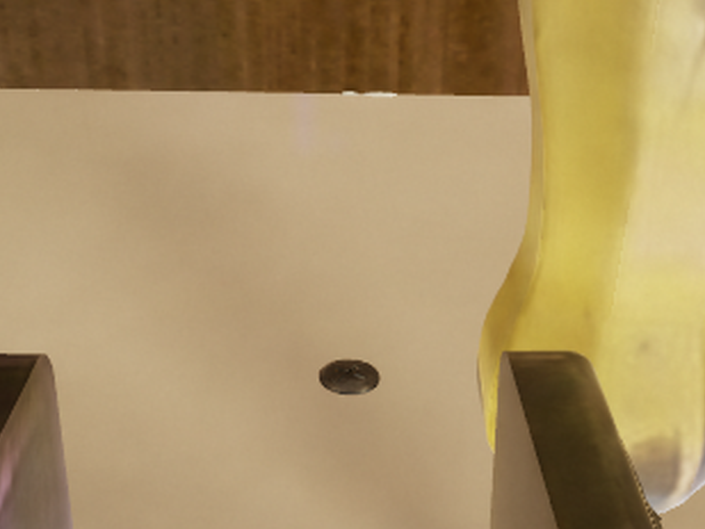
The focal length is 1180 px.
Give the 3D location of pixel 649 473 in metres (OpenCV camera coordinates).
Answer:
(0.034, 0.024, 0.137)

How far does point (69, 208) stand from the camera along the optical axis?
0.32 meters

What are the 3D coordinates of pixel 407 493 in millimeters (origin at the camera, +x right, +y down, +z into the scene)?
(10, 43, 220)

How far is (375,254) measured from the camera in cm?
30.3

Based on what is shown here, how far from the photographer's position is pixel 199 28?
97.0cm

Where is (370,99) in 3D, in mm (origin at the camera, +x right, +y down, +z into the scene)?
(6, -56, 400)

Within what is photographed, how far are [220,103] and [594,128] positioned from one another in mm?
281

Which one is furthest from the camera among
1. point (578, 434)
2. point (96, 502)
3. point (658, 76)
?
point (96, 502)

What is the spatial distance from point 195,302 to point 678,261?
6.61 inches

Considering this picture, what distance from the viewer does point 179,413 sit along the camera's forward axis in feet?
0.79

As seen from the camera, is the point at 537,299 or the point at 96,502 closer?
the point at 537,299

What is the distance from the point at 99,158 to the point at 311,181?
0.211 ft

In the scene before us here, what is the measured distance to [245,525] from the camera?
211mm

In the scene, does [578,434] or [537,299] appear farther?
[537,299]

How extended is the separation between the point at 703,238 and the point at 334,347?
0.14m

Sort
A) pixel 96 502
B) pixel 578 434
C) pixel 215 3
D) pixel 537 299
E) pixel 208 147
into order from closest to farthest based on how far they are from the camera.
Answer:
pixel 578 434
pixel 537 299
pixel 96 502
pixel 208 147
pixel 215 3

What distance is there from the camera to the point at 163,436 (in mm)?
233

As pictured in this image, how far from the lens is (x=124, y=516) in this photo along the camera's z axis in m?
0.21

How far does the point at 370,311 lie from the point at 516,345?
139 mm

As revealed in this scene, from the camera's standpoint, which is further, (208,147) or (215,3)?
(215,3)

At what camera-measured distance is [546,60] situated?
12.3 centimetres

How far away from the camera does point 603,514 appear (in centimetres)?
7.2
